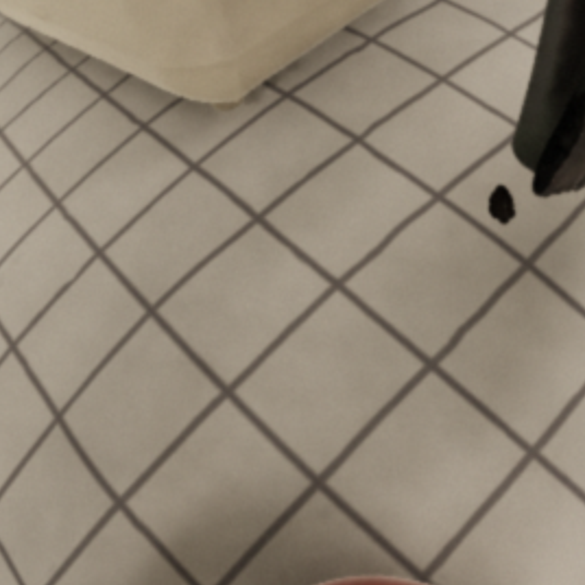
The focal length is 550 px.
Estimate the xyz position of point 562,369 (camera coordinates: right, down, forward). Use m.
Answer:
(0.079, 0.021, 0.147)

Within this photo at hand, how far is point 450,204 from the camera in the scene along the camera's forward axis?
0.592 feet

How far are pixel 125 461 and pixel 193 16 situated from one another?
135 millimetres

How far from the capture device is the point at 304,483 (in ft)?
0.485

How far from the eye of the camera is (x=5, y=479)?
0.553 ft

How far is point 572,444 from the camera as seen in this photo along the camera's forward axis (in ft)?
0.448

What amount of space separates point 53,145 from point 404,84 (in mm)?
156

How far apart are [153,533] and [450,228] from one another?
13.4cm

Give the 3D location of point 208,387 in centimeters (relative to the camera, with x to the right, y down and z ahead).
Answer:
(-2.6, 2.8, 16.6)

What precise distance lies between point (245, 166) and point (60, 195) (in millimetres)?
83

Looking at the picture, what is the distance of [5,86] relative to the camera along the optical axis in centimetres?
27.4

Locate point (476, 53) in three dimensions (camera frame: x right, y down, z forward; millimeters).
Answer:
(72, -106, 214)

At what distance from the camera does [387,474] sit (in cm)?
14.4

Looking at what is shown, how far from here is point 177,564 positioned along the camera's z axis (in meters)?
0.145

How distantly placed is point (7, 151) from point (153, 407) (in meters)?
0.164

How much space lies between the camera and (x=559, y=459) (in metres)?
0.135

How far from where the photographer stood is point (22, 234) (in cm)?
21.6
